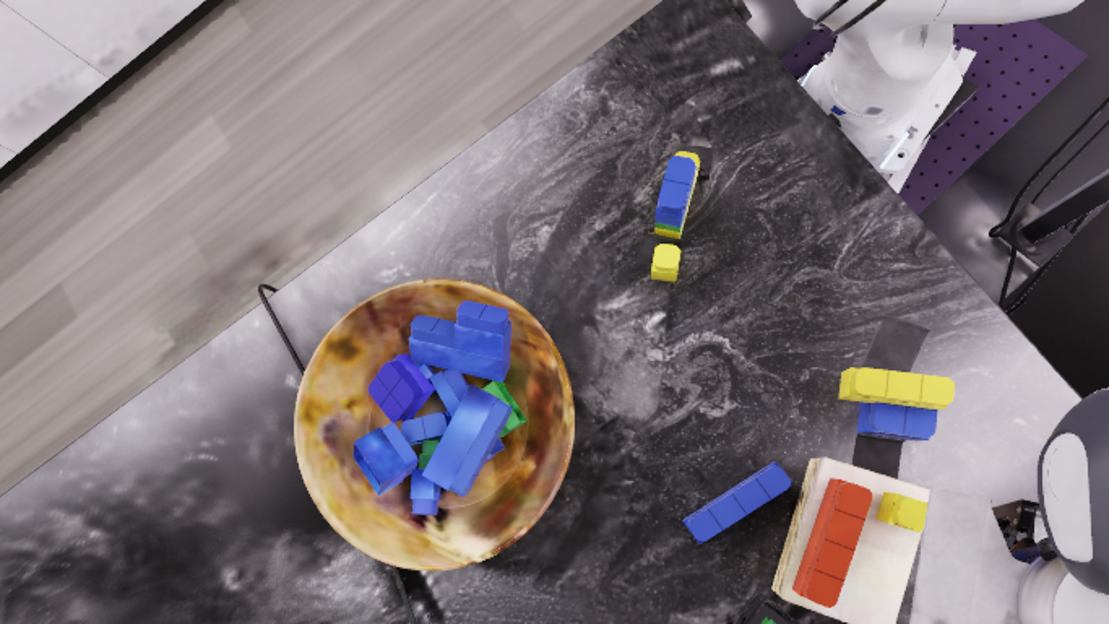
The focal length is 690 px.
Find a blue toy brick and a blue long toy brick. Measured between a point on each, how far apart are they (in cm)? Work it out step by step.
Blue toy brick: at (387, 459), depth ≈ 84.6 cm
Blue long toy brick: at (724, 511), depth ≈ 78.5 cm
Offset across the image ≈ 39.6 cm
Depth offset = 84.6 − 78.5 = 6.1 cm
Distance = √(offset across the image² + depth offset²) = √(39.6² + 6.1²) = 40.1 cm
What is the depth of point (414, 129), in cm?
205.9
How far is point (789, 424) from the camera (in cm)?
81.6
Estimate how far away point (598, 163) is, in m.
0.91
